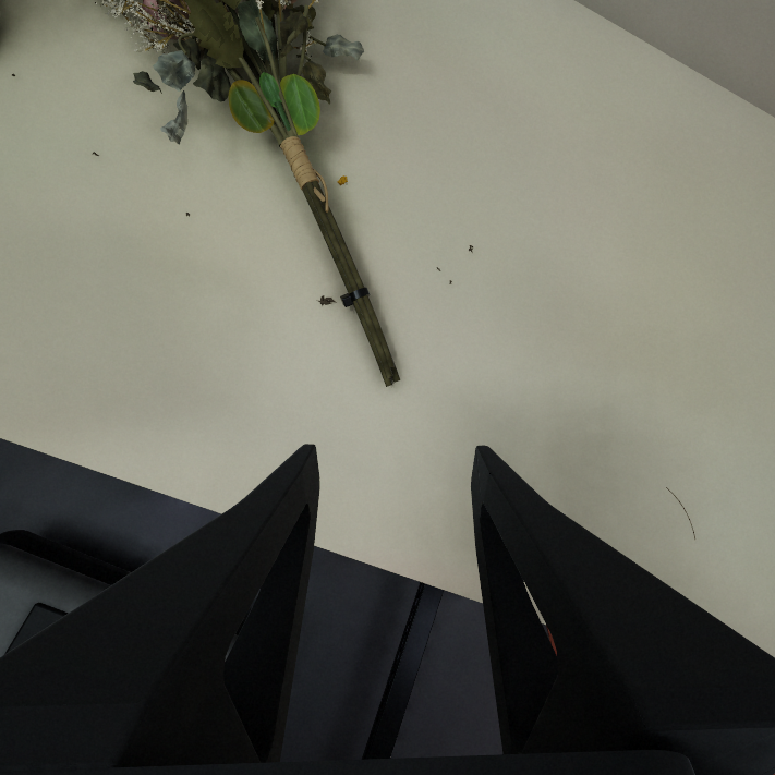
Exercise: find the lateral displacement from the fingertips to pixel column 133, row 36. Tell me briefly.
Answer: Best guess: 13.6 centimetres left.
What's the distance to the white flower bouquet at column 285, row 103 from the camera position? Tell me briefly.
Answer: Its depth is about 23.0 centimetres.
How far away is pixel column 597, row 92 from the hand's fingertips? Tell me briefly.
Answer: It measures 32.1 centimetres.
Exercise: find the lateral displacement from the fingertips to the white flower bouquet at column 285, row 103. Tell me briefly.
Answer: 5.3 centimetres left or so.
Moving forward 10 centimetres along where it's aimed, does the hand stay short of pixel column 133, row 36? True or false?
Answer: True
